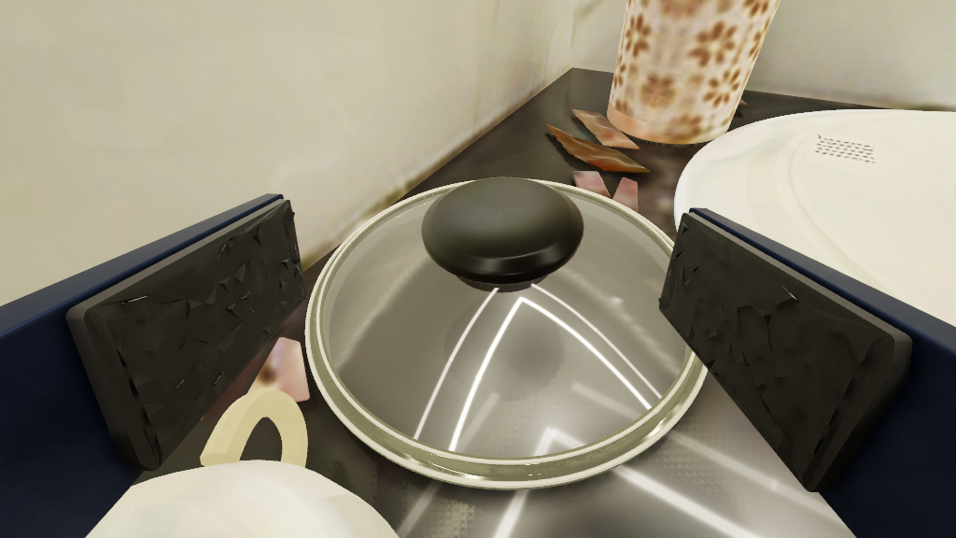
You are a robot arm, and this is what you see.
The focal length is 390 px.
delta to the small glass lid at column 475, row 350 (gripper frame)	0.1 in left / 1.5 in down / 0.6 in forward
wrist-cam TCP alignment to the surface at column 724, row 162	5.3 in right / 0.0 in up
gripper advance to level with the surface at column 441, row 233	1.5 in
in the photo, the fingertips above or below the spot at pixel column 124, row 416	above
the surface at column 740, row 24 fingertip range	8.5 in
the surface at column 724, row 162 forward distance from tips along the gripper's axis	5.4 in
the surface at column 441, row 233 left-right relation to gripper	left
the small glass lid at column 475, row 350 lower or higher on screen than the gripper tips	lower
